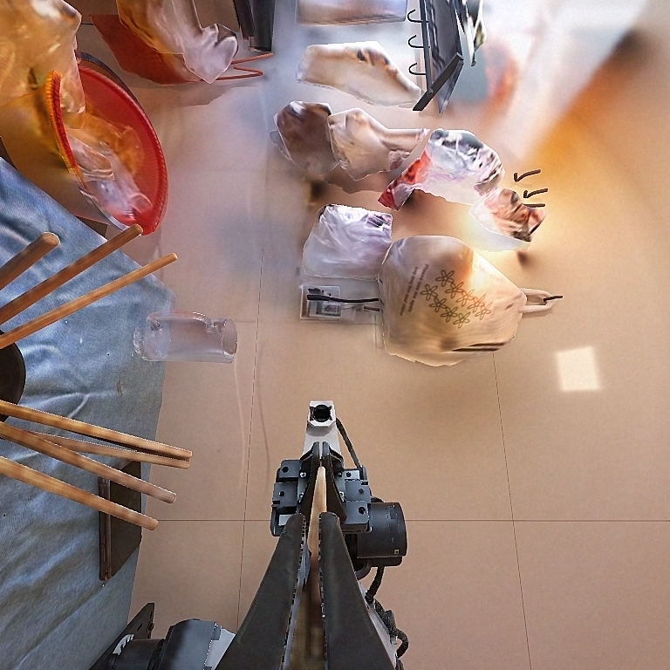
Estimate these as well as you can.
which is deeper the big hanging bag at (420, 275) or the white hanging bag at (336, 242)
the white hanging bag
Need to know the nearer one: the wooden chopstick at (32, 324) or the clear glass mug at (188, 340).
the wooden chopstick
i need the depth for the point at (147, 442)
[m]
0.22 m
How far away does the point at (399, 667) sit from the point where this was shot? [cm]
43 cm
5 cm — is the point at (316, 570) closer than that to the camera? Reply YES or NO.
NO
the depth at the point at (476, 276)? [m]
0.58 m
